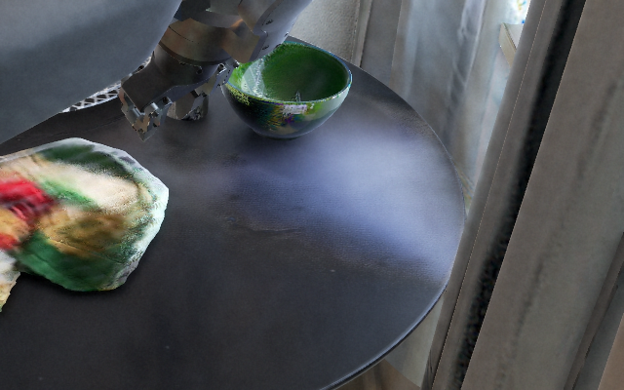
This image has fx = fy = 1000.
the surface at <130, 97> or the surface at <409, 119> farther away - the surface at <409, 119>
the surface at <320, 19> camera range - 128 cm
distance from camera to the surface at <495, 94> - 106 cm
